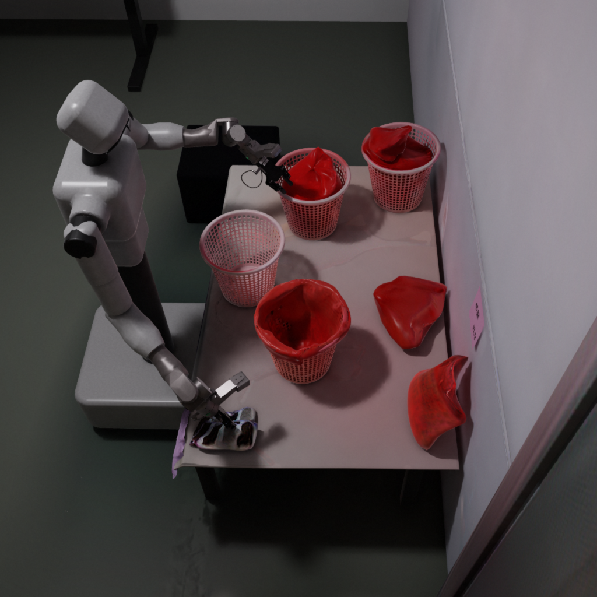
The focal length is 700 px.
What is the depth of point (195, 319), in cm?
282.6
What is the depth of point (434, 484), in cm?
266.3
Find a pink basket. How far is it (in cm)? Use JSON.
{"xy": [406, 209], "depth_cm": 286.0}
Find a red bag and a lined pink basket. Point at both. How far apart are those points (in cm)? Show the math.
Red bag: at (410, 301), depth ~ 251.0 cm
Lined pink basket: at (300, 328), depth ~ 246.5 cm
Offset in the image plane ~ 40.4 cm
Depth offset = 251.0 - 246.5 = 4.5 cm
Total distance = sqrt(offset in the image plane**2 + depth offset**2) = sqrt(40.4**2 + 4.5**2) = 40.6 cm
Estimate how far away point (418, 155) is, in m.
2.74
